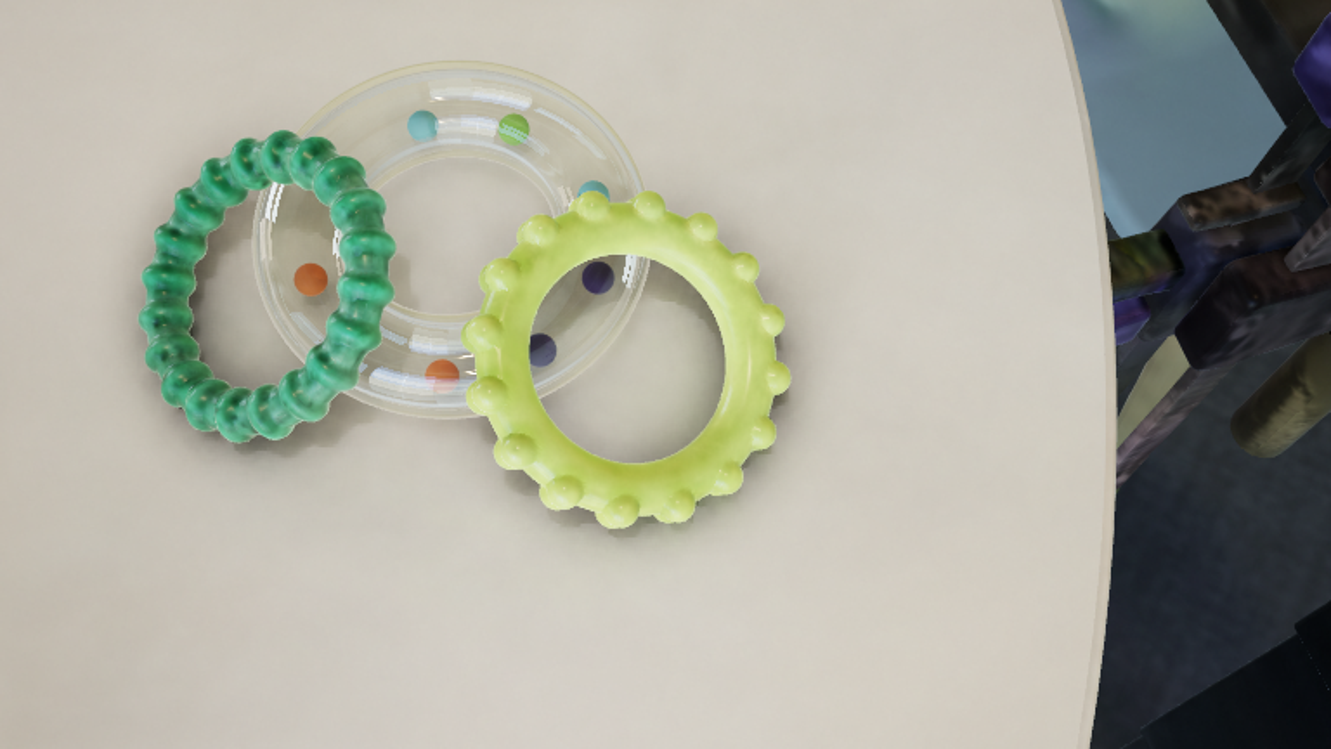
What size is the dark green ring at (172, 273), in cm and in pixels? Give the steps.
Real size ~ 6.2 cm
Edge pixels: (222, 434), (313, 135)
Size in pixels = sqrt((313 - 222)**2 + (434 - 135)**2) = 313 px
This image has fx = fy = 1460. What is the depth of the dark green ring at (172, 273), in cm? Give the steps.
Distance = focal length * real size / size in pixels = 1460 * 6.2 / 313 = 28.9 cm
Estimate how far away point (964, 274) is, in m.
0.320
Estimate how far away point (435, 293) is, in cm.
31.5
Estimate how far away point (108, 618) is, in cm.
28.3
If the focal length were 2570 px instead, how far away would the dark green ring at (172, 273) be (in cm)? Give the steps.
Distance = focal length * real size / size in pixels = 2570 * 6.2 / 313 = 50.9 cm
